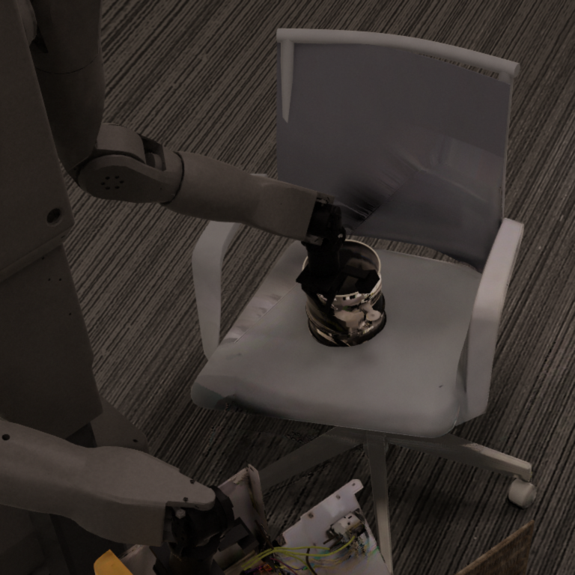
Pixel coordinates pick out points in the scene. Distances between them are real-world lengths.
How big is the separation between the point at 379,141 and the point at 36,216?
40.42 inches

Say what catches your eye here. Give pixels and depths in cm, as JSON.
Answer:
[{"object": "light grey office chair", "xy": [388, 109], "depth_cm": 294.1}]

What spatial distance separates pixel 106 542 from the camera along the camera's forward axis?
2758 millimetres

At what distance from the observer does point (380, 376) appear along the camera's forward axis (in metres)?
2.842

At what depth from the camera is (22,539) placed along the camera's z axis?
2.832 m

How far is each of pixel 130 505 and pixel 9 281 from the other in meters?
0.489

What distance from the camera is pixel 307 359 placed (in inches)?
114.39

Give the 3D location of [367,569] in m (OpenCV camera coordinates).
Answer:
(0.130, 0.459, 2.453)

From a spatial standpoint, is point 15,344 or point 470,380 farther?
point 470,380

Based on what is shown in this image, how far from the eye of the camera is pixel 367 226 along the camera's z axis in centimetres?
311.1

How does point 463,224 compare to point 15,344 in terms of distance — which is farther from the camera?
point 463,224

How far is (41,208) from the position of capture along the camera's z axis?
6.959 feet

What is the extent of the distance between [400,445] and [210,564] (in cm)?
123.7

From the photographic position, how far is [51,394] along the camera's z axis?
2.424m

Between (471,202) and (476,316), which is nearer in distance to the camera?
(476,316)

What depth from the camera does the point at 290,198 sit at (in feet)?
8.552

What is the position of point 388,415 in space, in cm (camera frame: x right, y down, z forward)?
(18.6, 23.5, 277.9)

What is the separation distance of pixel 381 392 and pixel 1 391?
2.550ft
